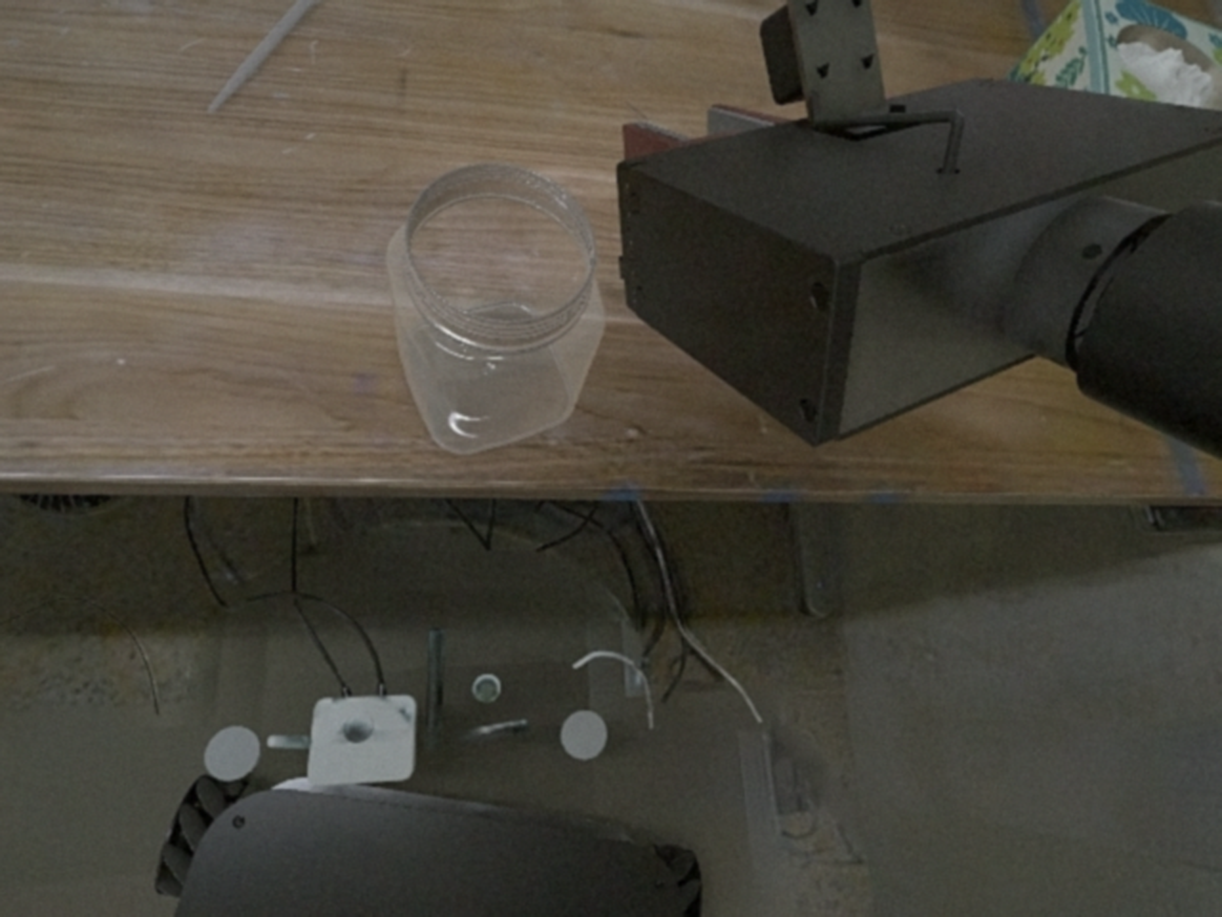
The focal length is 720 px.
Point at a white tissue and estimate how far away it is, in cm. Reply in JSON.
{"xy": [1156, 75], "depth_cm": 41.7}
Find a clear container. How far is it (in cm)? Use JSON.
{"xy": [451, 268], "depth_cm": 38.6}
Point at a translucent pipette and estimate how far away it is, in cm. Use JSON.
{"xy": [296, 8], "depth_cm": 46.7}
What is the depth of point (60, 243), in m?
0.391
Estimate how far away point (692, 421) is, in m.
0.436
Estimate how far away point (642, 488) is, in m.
0.416
